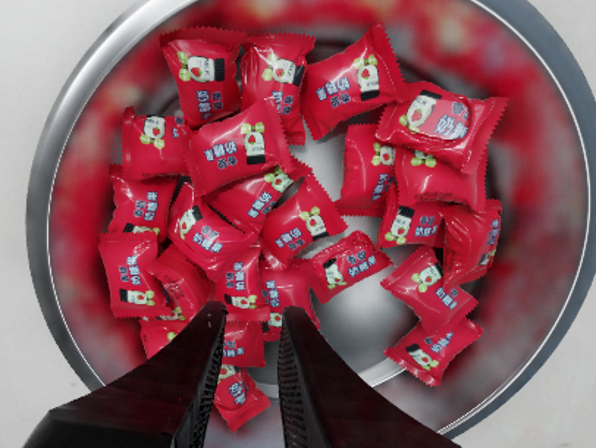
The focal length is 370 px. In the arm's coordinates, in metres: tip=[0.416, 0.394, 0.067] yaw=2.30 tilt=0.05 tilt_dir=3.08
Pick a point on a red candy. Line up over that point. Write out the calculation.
Red candy: pixel (138, 291)
Spot straight below the gripper: (252, 266)
Offset right in the picture: about -0.051 m
Offset up in the picture: about -0.013 m
Picture right, in the arm's axes = (cos(yaw), sin(yaw)) = (cos(2.30), sin(2.30)) = (-0.666, 0.746)
Picture up, in the arm's axes = (-sin(yaw), cos(yaw)) = (-0.746, -0.666)
Move = offset right * picture right + offset up * picture up = -0.051 * (-0.666, 0.746) + (-0.013) * (-0.746, -0.666) = (0.044, -0.029) m
New position = tip + move = (0.416, 0.394) + (0.044, -0.029) = (0.460, 0.365) m
Length of the move = sqrt(0.044^2 + (-0.029)^2) = 0.053 m
Already lined up (within 0.02 m)? 0.053 >= 0.02, so no
